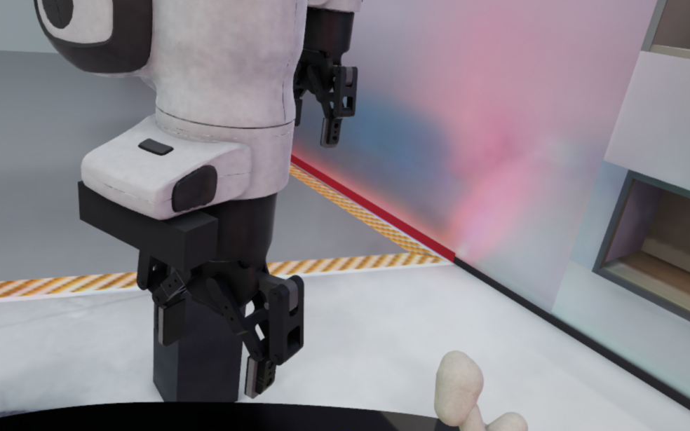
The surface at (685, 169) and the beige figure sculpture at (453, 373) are 1.20 m apart.
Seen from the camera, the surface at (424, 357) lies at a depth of 1.45 m.
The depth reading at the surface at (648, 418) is 1.36 m.
